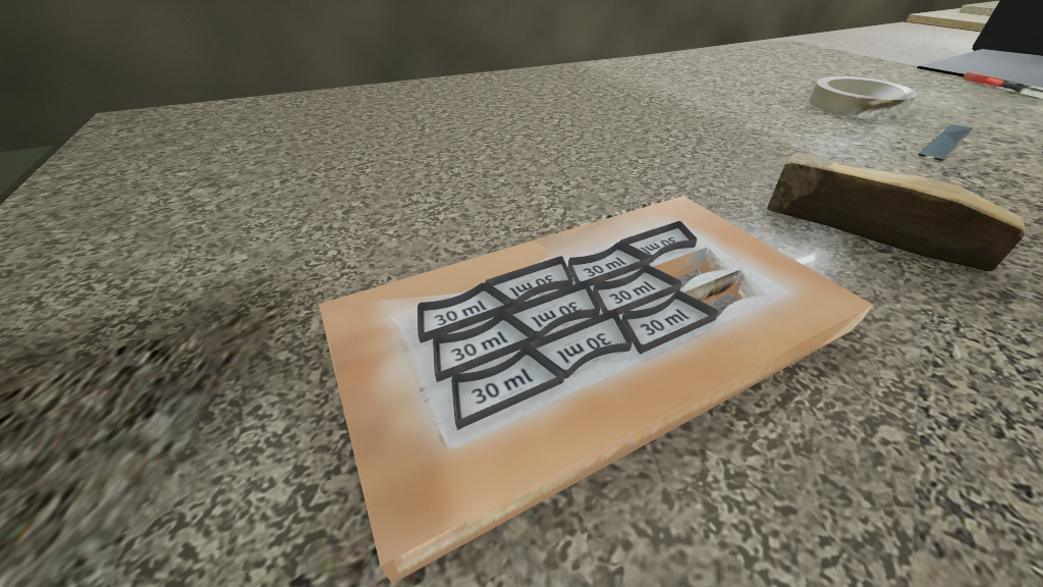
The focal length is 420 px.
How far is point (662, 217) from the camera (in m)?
0.294
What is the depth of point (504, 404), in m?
0.174
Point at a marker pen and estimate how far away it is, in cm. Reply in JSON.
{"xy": [1026, 89], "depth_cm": 56.8}
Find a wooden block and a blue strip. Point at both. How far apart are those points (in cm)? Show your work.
Wooden block: pixel (975, 234), depth ≈ 26.5 cm
Blue strip: pixel (935, 149), depth ≈ 42.5 cm
Difference across the image ≈ 17.1 cm
Depth difference = 42.5 - 26.5 = 16.0 cm
Distance = sqrt(difference across the image^2 + depth difference^2) = sqrt(17.1^2 + 16.0^2) = 23.4 cm
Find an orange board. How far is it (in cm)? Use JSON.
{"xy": [522, 338], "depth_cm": 20.7}
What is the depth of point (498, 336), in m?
0.208
